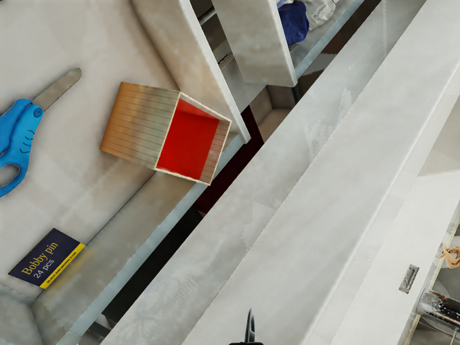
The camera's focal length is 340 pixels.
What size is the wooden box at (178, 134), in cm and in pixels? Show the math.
True span ≈ 11.2 cm
Endpoints: (111, 112), (223, 149)
Span in pixels = √((223 − 111)² + (149 − 112)²) = 118 px
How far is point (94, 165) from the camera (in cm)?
33.4
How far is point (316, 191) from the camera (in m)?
0.260
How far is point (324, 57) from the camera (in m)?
0.759
